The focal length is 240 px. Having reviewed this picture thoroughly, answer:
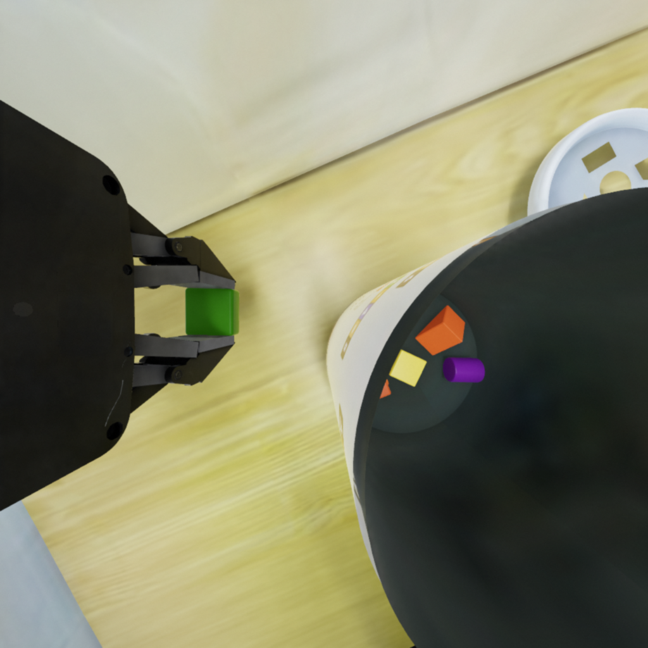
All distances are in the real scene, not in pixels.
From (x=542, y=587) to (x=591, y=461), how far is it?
3.44 inches

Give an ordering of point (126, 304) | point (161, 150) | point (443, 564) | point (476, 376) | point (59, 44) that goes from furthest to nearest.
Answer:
point (476, 376)
point (161, 150)
point (443, 564)
point (59, 44)
point (126, 304)

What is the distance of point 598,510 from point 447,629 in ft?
0.413

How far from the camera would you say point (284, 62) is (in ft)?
0.463

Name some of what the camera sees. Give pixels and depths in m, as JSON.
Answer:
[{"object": "purple round block", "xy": [469, 368], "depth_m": 0.262}, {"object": "orange block", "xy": [439, 329], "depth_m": 0.264}, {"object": "green cube block", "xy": [209, 308], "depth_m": 0.153}]

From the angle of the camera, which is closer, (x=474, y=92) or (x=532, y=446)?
(x=532, y=446)

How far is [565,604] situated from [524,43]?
0.433 metres

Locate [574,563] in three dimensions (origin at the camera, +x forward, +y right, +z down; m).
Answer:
(0.130, 0.138, 0.132)

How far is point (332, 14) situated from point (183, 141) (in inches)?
4.48

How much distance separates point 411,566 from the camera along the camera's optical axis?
115mm

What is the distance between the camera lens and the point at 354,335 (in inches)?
5.49

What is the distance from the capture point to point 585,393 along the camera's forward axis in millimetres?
174

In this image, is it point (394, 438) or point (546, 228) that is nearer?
point (546, 228)

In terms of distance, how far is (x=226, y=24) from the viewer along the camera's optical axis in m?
0.117

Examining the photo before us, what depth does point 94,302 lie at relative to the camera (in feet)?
0.200

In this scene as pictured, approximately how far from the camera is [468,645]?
3.72 inches

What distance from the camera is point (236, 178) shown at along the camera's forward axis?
0.698ft

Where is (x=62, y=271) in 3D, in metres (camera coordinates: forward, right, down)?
(0.054, -0.060, -0.012)
